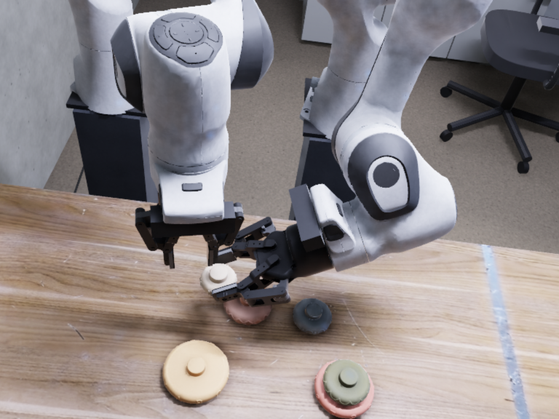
The yellow orange ring at (196, 381) or the point at (39, 135), farther from camera?
1: the yellow orange ring at (196, 381)
2: the point at (39, 135)
2: the point at (39, 135)
Please determine how far apart the green ring at (349, 387) and the blue grey ring at (314, 313) are.
1: 15.3 in
2: 7.3 in
3: 5.1 in
4: 10.6 in
3: 5.1 in
Checking: how far is the blue grey ring at (314, 313) from my camera right now?
1: 33.8 in
2: 58.6 in
1: 33.8 in
